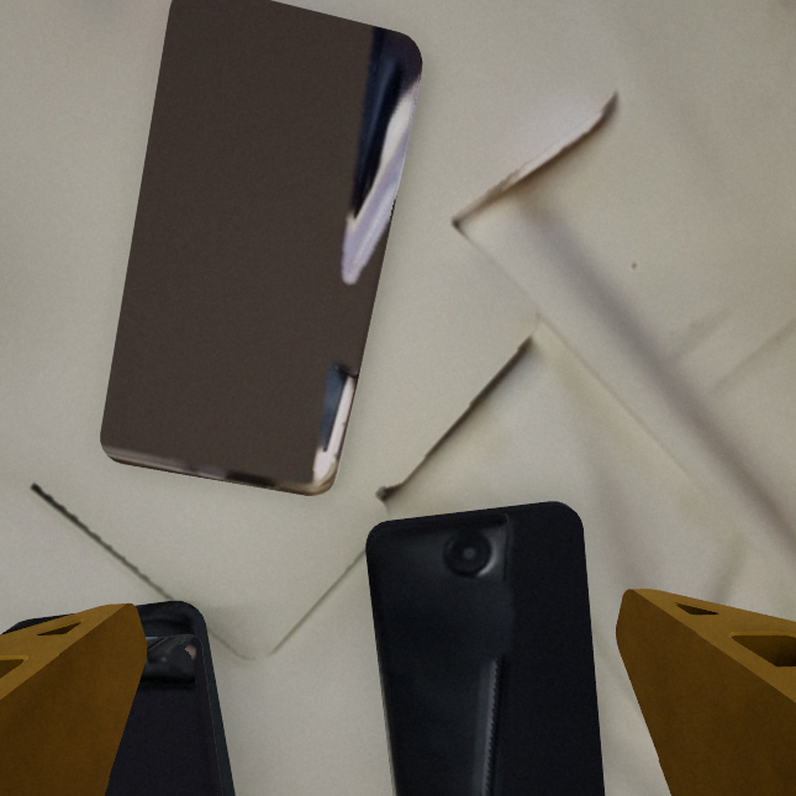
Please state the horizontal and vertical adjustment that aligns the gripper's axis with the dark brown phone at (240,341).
Move 4.1 cm left and 4.1 cm up.
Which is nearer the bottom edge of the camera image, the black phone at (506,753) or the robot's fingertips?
The black phone at (506,753) is closer to the bottom edge than the robot's fingertips.
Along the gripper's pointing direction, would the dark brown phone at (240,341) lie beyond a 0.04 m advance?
yes
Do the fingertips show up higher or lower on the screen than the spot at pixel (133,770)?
In the photo, the fingertips appear higher than the spot at pixel (133,770).
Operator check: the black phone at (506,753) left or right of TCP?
Easy: right.
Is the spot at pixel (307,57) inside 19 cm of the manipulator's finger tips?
yes
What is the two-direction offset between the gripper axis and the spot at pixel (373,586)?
Shift 0.2 cm left and 3.3 cm down.
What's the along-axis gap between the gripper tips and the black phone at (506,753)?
About 2.6 cm, forward only.
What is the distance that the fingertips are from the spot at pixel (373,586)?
Around 5.4 cm to the spot at pixel (373,586).
